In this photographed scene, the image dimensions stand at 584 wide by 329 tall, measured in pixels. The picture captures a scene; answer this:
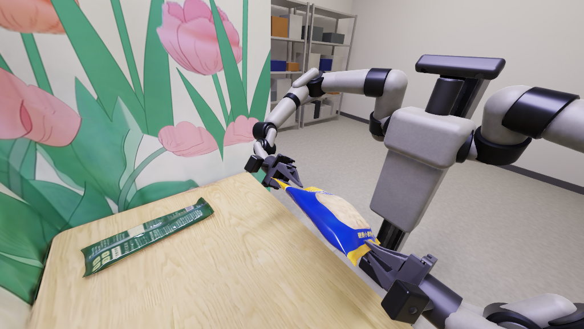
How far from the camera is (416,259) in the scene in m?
0.29

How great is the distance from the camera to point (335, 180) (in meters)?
2.17

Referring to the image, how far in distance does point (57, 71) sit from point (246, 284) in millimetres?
663

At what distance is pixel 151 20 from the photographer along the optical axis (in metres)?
0.53

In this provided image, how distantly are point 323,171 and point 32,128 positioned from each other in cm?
211.4

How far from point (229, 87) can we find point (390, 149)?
592 millimetres

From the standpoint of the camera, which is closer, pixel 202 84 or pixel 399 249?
pixel 202 84

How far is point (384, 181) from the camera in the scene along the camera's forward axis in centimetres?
70.4

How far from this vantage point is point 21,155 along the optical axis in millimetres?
468

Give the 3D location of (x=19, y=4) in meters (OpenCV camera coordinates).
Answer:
(-0.543, -0.317, 0.388)

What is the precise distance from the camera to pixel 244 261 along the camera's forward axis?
19.99 inches

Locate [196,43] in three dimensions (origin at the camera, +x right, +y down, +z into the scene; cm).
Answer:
(-28.6, -36.2, 58.3)

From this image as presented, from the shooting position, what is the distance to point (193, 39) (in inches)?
22.68

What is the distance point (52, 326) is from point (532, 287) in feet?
7.34

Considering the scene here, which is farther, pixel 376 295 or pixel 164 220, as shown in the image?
pixel 164 220

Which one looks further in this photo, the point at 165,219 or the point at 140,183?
the point at 140,183

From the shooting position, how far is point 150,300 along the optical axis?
418 millimetres

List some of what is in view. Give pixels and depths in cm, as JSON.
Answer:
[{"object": "long green bag", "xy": [104, 259], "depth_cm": 47.4}]
